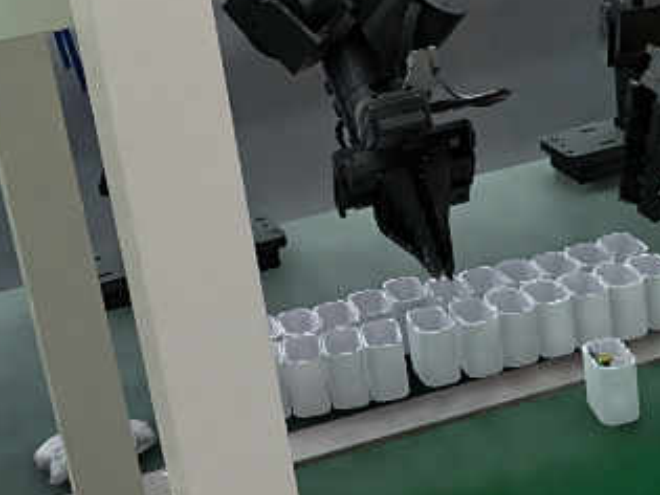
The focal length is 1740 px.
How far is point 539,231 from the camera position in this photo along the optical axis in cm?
145.3

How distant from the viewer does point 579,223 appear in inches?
57.40

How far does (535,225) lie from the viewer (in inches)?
57.77

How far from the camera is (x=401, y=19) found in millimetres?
1219

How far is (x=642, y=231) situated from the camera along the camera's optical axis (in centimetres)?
142.2

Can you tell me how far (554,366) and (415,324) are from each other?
0.10 meters

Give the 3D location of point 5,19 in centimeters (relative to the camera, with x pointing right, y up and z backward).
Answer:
(-10.9, 7.6, -59.3)

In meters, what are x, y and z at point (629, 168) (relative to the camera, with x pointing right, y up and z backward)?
(0.204, 0.054, -1.178)

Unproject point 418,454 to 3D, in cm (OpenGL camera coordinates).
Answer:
(5.8, -13.6, -113.7)

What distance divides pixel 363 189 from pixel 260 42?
5.74 inches

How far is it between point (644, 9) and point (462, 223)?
238 millimetres

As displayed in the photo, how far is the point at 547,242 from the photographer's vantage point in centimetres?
142.9

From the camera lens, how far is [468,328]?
47.26 inches

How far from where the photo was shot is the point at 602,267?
125.9 centimetres

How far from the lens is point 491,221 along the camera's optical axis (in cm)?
149.0
